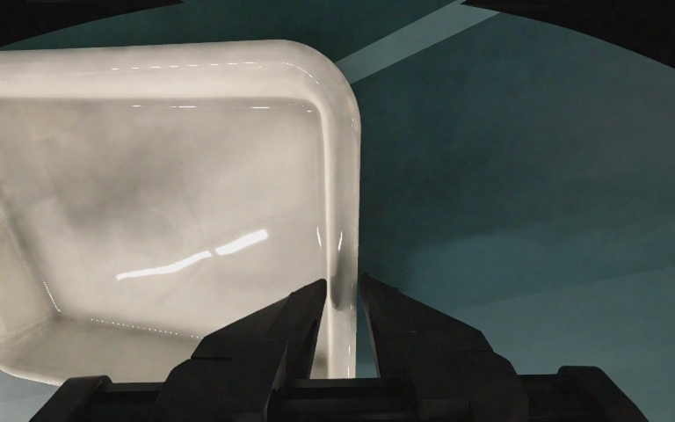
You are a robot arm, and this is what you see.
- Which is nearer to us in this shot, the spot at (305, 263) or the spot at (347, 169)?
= spot at (347, 169)
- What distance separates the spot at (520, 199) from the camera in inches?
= 6.1
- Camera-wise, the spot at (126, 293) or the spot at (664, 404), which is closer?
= spot at (664, 404)
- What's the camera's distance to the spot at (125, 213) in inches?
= 8.1
